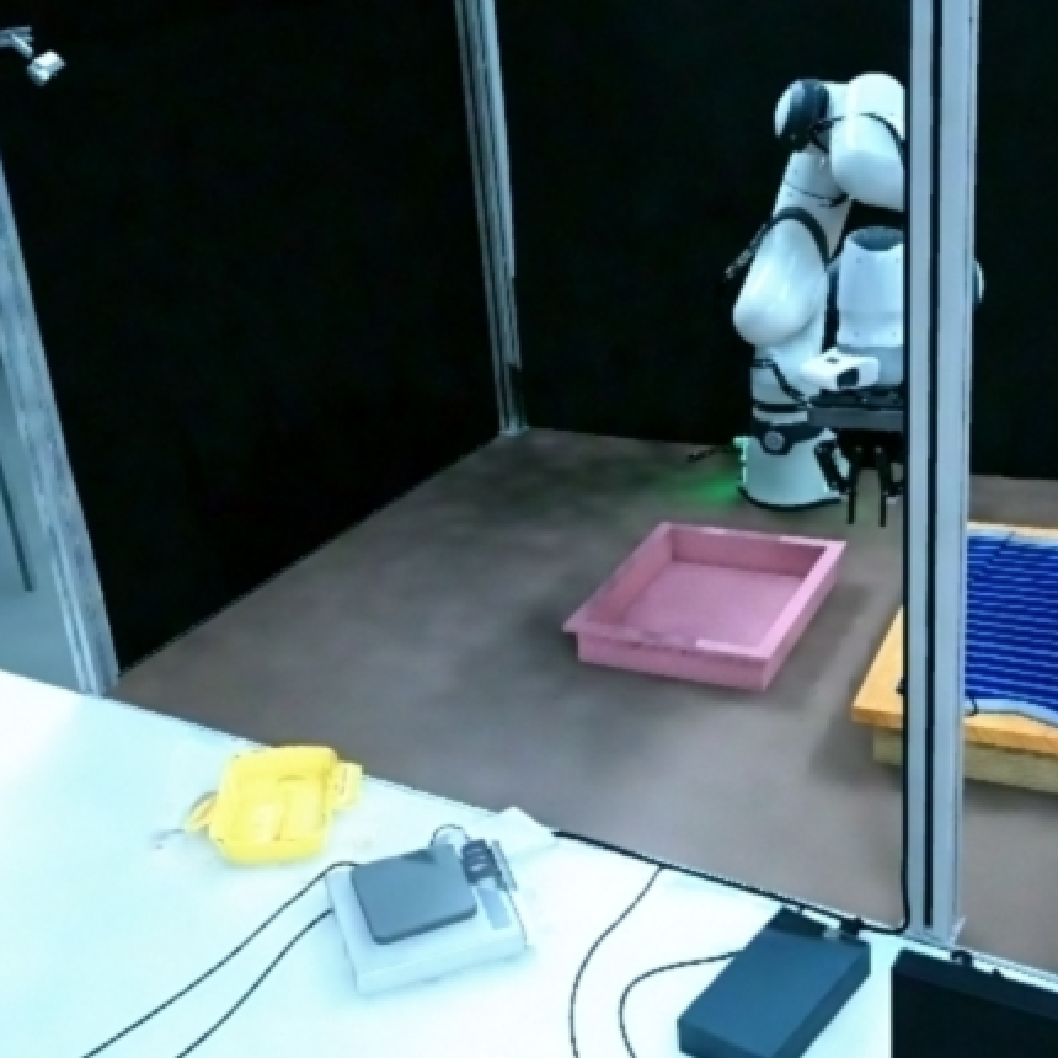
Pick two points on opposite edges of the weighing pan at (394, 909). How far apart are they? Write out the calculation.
Actual size ~ 11.5 cm
Opposite edges: (362, 908), (466, 875)
Apparent size = sqrt((466 - 362)**2 + (908 - 875)**2) = 109 px
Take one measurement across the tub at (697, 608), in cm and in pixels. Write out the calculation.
Actual size ~ 30.8 cm
Opposite edges: (593, 593), (811, 617)
Apparent size = sqrt((811 - 593)**2 + (617 - 593)**2) = 219 px
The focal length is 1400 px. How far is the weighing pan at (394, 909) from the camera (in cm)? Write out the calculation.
Distance from the camera = focal length * actual size / apparent size = 1400 * 11.5 / 109 = 147.7 cm
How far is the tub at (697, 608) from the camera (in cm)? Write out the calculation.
Distance from the camera = focal length * actual size / apparent size = 1400 * 30.8 / 219 = 196.9 cm
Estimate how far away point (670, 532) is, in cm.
220.0
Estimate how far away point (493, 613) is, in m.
2.128
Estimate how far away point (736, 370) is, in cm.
260.2
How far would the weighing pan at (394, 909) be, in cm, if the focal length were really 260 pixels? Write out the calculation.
Distance from the camera = focal length * actual size / apparent size = 260 * 11.5 / 109 = 27.4 cm
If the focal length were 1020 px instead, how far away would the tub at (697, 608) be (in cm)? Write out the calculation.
Distance from the camera = focal length * actual size / apparent size = 1020 * 30.8 / 219 = 143.5 cm
